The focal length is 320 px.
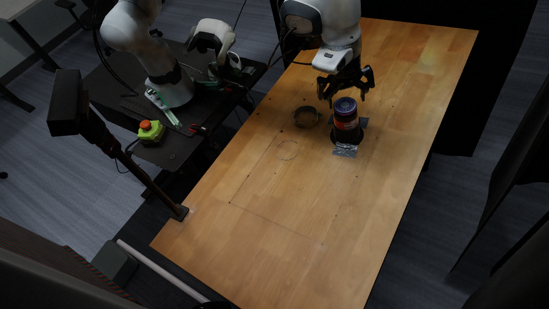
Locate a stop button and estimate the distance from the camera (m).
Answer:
(154, 138), 1.164 m

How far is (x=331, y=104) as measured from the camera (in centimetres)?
88.5

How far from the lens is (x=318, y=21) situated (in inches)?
26.80

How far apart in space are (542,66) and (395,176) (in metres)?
1.933

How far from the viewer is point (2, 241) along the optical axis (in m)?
1.101

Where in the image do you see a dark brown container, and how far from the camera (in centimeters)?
[346,119], 91.0 centimeters

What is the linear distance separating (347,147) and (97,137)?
668mm

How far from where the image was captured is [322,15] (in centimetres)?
67.3

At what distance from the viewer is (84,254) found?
2.008 m

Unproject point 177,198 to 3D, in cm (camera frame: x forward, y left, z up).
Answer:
(210.3, 63.4, -28.6)

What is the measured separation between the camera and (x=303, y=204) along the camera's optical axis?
90.6 cm

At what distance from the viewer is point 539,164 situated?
1515 millimetres

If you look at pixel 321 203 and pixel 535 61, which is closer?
pixel 321 203

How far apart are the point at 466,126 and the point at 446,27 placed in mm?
634

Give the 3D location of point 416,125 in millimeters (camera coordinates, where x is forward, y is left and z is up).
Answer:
(978, -432, 89)

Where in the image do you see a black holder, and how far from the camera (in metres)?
(344, 148), 0.984 metres

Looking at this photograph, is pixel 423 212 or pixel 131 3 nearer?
pixel 131 3

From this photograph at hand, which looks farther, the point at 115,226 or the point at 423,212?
the point at 115,226

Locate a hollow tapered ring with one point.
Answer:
(238, 66)

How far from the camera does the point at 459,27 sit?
1247 millimetres

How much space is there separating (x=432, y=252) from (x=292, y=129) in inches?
40.26
